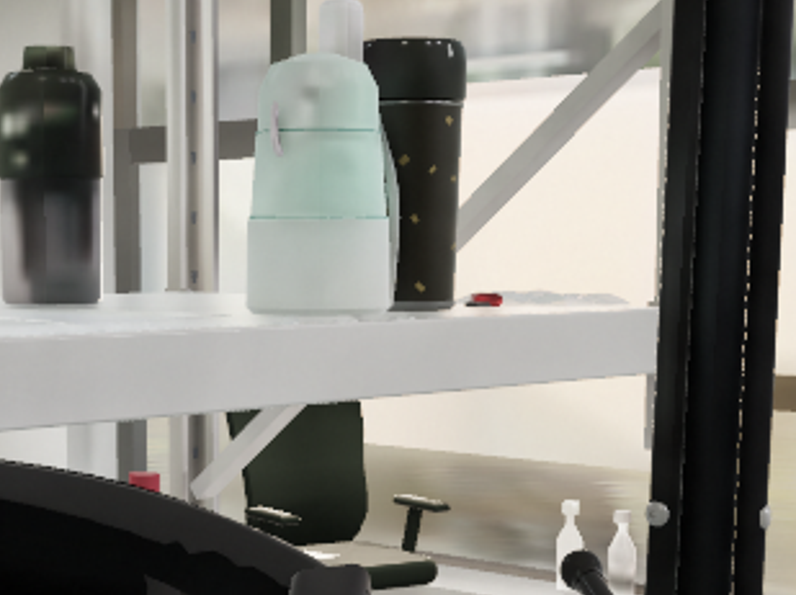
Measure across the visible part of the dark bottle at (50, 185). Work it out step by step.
Actual size: about 20.3 cm
Opposite edges: (50, 46), (50, 303)
Size in pixels = 303 - 46 = 257 px
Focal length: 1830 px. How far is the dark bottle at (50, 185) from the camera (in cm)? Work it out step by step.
Depth = focal length * actual size / size in pixels = 1830 * 20.3 / 257 = 144.5 cm
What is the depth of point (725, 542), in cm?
78.0
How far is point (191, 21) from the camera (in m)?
1.86
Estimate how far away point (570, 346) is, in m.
1.34
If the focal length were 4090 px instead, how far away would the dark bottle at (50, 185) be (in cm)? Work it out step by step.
Depth = focal length * actual size / size in pixels = 4090 * 20.3 / 257 = 323.1 cm
